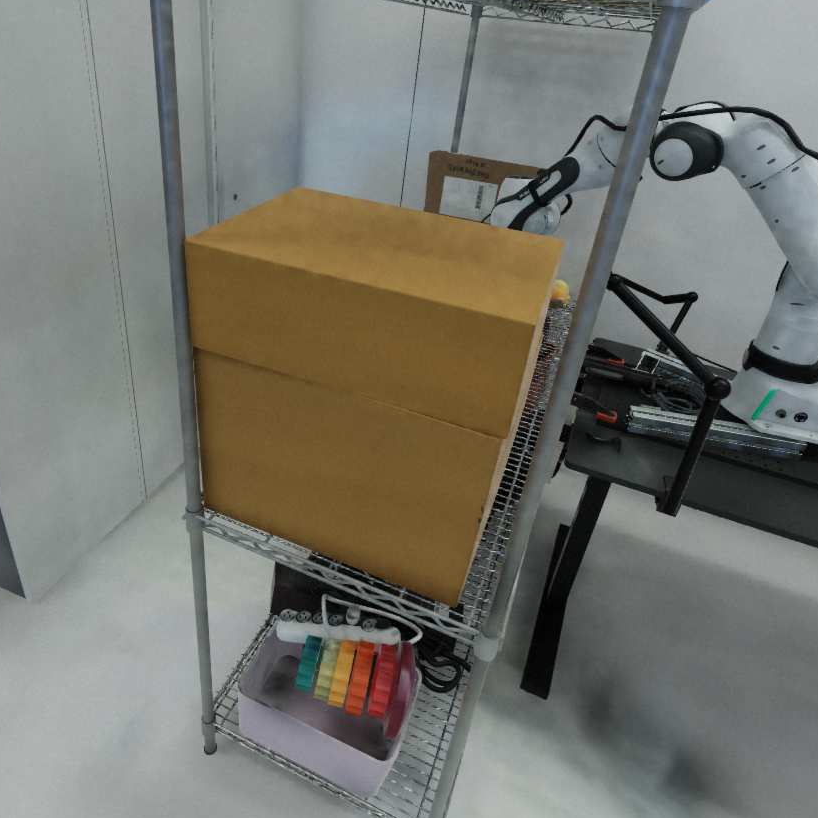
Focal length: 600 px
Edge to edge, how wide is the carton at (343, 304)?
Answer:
Approximately 44.6 cm.
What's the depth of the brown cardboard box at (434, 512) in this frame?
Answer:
Approximately 80.5 cm.
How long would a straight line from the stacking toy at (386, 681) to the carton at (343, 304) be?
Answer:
Approximately 80.3 cm.
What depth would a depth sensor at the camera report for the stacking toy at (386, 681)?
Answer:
Approximately 113.8 cm.
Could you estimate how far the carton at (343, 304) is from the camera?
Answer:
Approximately 71.2 cm.
